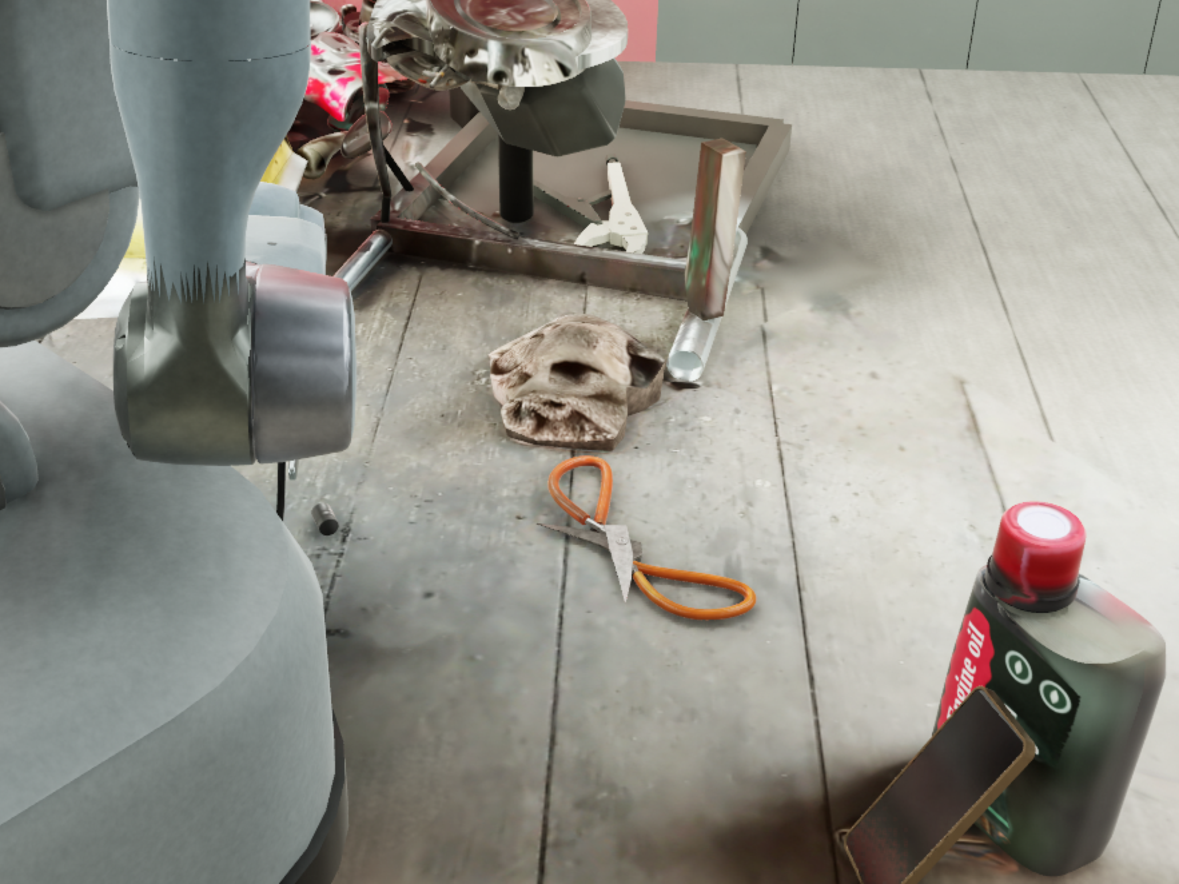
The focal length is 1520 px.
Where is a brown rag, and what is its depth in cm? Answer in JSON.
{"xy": [606, 379], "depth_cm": 139.3}
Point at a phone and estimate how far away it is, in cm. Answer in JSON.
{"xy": [972, 764], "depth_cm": 91.8}
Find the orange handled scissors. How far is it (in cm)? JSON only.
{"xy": [609, 541], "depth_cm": 124.3}
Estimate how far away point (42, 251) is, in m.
0.791
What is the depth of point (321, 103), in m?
1.894
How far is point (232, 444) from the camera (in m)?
0.710
